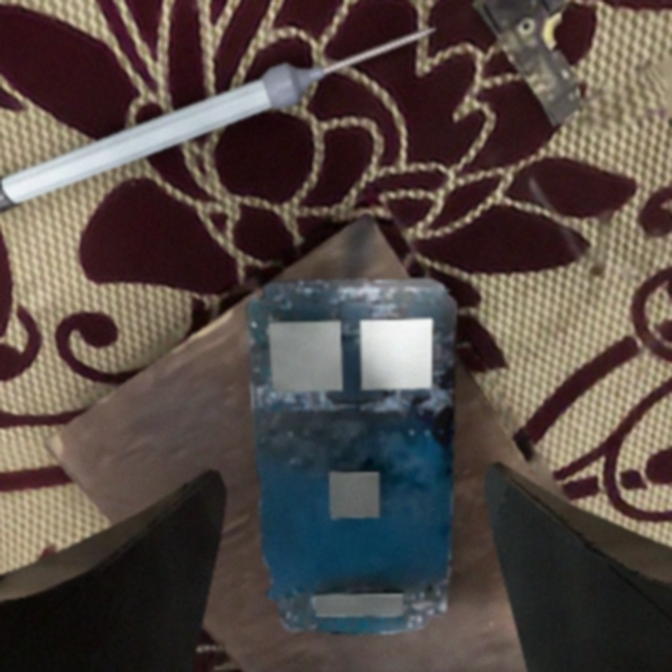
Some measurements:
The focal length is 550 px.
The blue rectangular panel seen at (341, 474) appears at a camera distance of one hundred fifty-nine millimetres.
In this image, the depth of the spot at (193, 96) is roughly one hundred sixty-three millimetres.
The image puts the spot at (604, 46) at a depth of one hundred fifty-nine millimetres.
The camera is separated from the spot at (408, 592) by one hundred sixty-eight millimetres.
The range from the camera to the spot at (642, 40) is one hundred fifty-eight millimetres.
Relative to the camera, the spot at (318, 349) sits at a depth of one hundred fifty-three millimetres.
